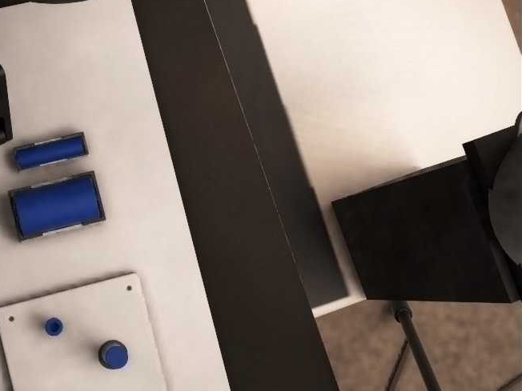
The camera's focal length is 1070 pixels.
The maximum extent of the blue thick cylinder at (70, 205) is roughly 2.5 in.
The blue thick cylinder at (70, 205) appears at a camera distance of 31.1 in.
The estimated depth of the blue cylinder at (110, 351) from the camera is 30.1 in.
